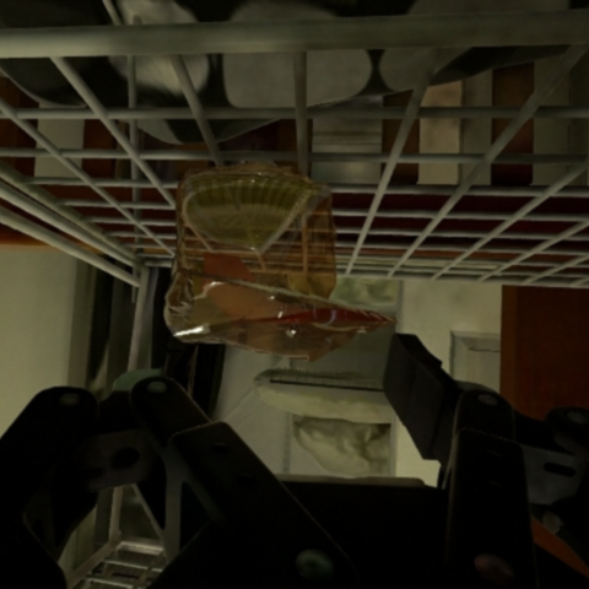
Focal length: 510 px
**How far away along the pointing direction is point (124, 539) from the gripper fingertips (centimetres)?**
10.4 cm

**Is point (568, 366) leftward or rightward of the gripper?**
Right

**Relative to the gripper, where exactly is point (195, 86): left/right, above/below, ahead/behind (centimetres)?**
3.6 cm left; 8.3 cm up; 25.1 cm forward

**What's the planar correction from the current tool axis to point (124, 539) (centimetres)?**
8.6 cm left; 19.1 cm down

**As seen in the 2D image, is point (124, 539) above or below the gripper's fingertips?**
Below

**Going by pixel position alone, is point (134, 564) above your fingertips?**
No

